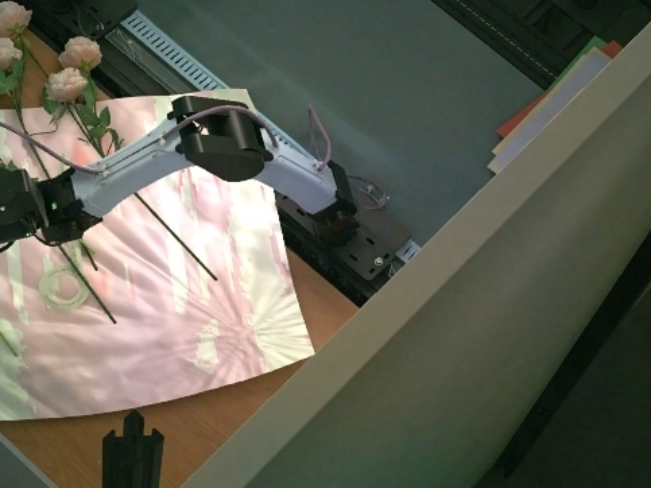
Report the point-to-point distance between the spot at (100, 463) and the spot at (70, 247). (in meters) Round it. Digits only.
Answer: 0.3
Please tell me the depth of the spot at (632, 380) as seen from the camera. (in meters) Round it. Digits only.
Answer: 3.2
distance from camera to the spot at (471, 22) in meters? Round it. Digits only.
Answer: 2.6
